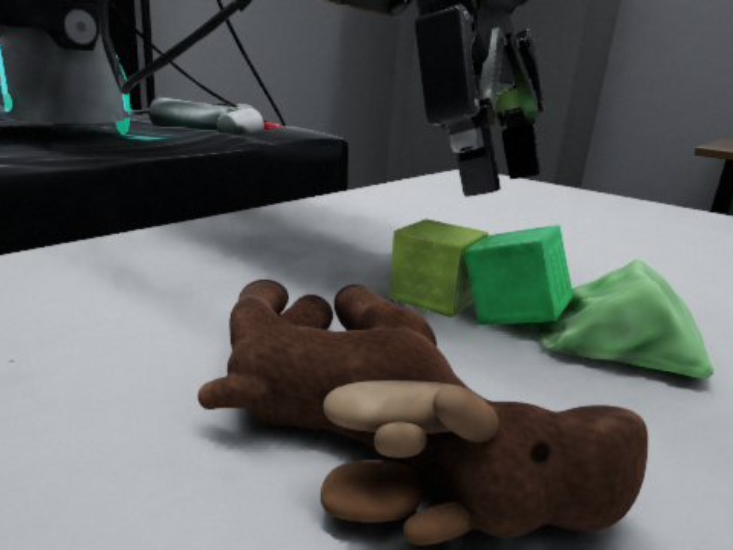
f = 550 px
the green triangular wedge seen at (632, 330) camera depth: 32.5 cm
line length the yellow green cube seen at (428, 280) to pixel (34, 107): 54.8 cm
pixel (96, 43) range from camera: 67.6 cm
